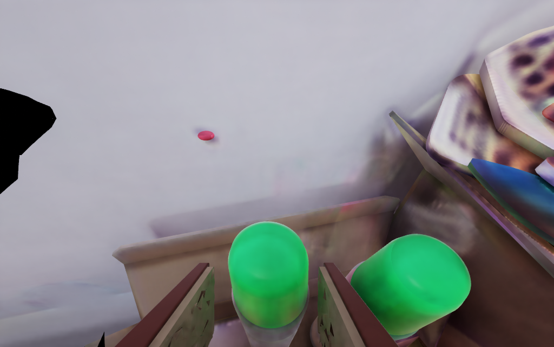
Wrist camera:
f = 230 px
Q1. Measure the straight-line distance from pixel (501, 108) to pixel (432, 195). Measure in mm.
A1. 53

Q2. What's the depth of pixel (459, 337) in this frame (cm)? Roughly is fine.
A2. 13

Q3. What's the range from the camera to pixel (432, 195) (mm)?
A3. 124

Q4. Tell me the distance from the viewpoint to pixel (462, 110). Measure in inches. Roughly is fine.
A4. 4

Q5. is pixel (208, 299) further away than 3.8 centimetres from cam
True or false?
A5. True.

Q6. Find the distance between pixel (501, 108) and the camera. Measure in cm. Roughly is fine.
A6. 8

